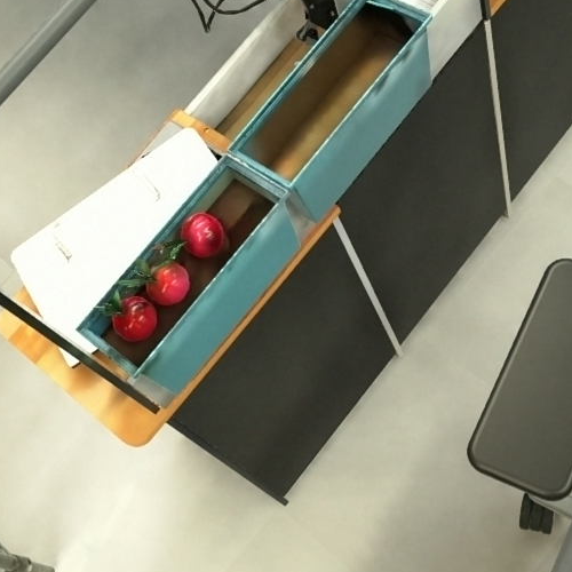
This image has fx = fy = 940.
(1) does the camera sit more than 1.8 m from the teal planter box @ (359, 82)
Write 1 for yes and 0 for no.
Solution: 0
(2) Tell me the distance from the camera to point (33, 374).
Solution: roughly 1.91 m
(3) How far away from the viewer does the radish @ (137, 325) sit?
Solution: roughly 1.01 m
